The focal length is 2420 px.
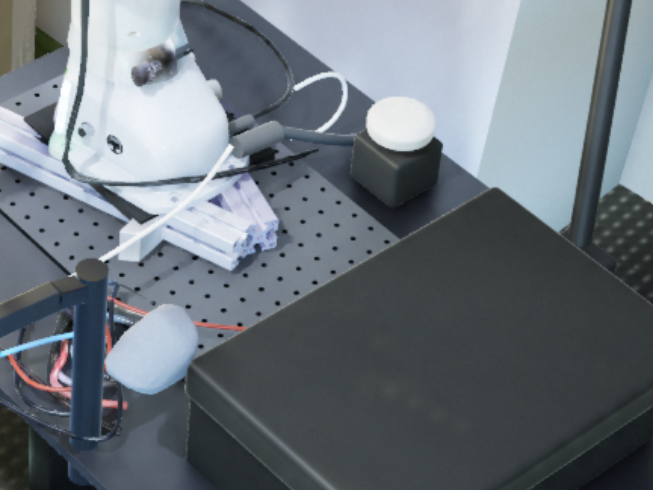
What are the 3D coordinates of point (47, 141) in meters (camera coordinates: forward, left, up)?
(2.537, 0.293, 0.109)

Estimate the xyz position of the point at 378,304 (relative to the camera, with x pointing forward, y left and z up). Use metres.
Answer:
(2.284, -0.049, -0.056)

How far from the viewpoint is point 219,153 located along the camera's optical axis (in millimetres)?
2504

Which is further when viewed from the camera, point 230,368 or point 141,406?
point 141,406

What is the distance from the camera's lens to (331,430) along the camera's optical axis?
2.162 meters

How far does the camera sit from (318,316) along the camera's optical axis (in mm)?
2265

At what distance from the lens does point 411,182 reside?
2581mm

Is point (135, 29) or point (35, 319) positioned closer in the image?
point (35, 319)

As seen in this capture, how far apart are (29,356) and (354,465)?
0.414 meters

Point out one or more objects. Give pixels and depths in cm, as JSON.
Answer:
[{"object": "black rectangular box", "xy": [428, 377], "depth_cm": 222.1}, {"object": "push button box", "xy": [401, 123], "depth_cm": 254.5}]

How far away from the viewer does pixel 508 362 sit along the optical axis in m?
2.244

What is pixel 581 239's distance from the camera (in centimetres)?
252.5

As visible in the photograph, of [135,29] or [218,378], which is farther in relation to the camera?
[135,29]

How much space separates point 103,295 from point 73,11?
1.326 ft

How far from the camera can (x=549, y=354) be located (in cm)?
225.6

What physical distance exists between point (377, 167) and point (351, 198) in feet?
0.160

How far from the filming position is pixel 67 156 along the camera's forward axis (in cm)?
245.4

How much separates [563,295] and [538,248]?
0.217ft
